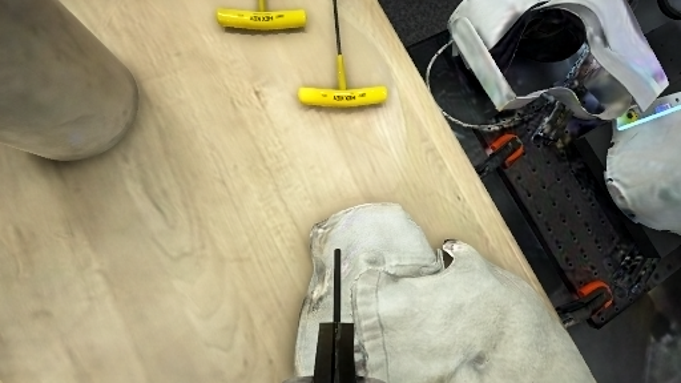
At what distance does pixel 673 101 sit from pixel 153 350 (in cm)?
65.0

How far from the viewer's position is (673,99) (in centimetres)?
40.4

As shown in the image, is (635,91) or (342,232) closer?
(342,232)

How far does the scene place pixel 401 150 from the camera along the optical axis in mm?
283

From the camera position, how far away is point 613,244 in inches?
16.09

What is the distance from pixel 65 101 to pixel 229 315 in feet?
0.602

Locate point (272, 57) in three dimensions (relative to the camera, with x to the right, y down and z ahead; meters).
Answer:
(-0.063, -0.123, 0.283)

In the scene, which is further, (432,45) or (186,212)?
(432,45)

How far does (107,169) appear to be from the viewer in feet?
0.822

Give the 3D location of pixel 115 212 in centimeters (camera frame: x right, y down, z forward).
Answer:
(-18.1, 1.7, 24.6)

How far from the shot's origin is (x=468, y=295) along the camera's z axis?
22.1 centimetres

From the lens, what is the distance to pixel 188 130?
0.863ft

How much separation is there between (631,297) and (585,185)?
154mm

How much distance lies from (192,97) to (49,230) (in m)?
0.151

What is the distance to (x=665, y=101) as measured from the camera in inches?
15.81

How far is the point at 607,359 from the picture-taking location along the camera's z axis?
0.397 metres

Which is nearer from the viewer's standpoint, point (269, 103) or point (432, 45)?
point (269, 103)
